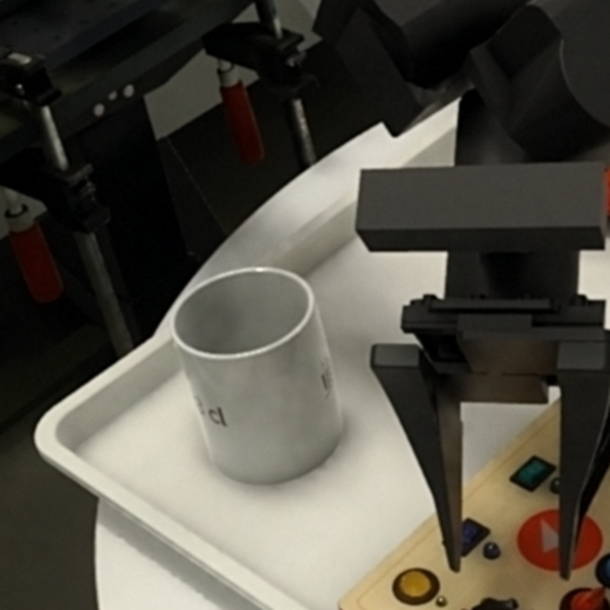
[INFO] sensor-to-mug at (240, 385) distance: 73.2 cm.
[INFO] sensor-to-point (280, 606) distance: 67.3 cm.
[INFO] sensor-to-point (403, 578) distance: 66.2 cm.
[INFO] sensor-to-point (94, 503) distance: 186.7 cm.
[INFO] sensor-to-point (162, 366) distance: 86.4 cm.
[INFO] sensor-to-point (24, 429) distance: 201.8 cm.
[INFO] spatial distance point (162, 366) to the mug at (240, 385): 14.4 cm.
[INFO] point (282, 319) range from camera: 79.8 cm.
